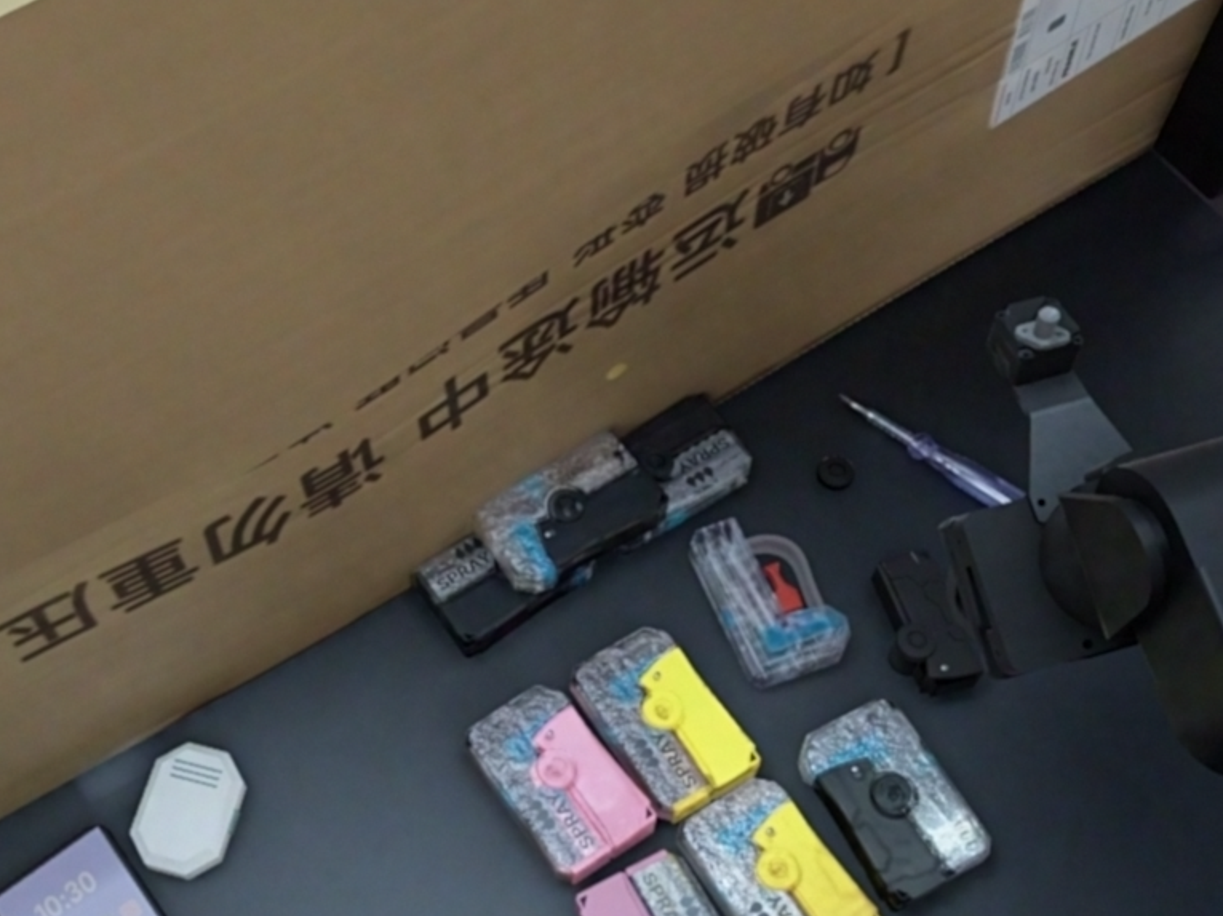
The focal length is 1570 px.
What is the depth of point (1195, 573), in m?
0.50
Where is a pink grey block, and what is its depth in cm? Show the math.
Pixel: (528, 732)
Endpoints: (506, 705), (614, 856)
Size in the image = √((614 - 506)² + (856 - 705)²) = 186 px
Physical size ≈ 9.2 cm
Depth = focal length · physical size / size in the image = 1570 · 9.2 / 186 = 77.7 cm
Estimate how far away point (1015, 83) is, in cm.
79.3
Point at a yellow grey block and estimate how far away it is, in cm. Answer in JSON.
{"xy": [747, 856], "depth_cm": 75.6}
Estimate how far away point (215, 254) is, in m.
0.54
